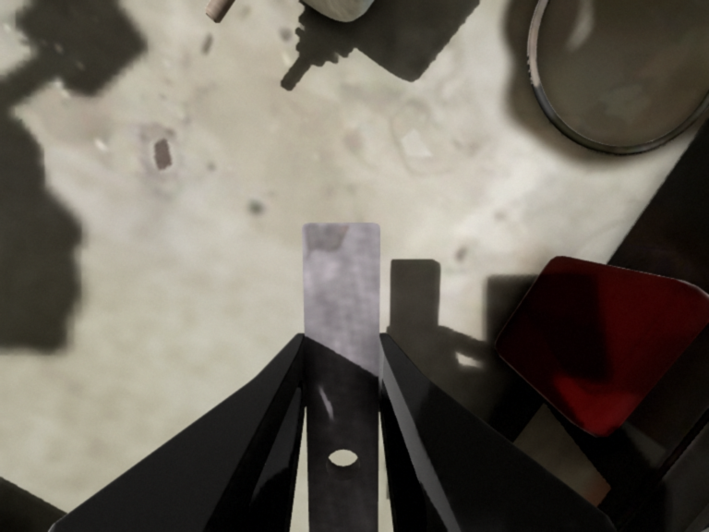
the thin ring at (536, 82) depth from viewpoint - 17.5 cm
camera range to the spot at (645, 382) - 11.6 cm
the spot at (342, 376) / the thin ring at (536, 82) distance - 17.4 cm
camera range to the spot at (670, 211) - 16.6 cm
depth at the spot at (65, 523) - 4.1 cm
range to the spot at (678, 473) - 10.0 cm
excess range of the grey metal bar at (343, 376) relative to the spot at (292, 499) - 2.0 cm
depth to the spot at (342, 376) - 11.1 cm
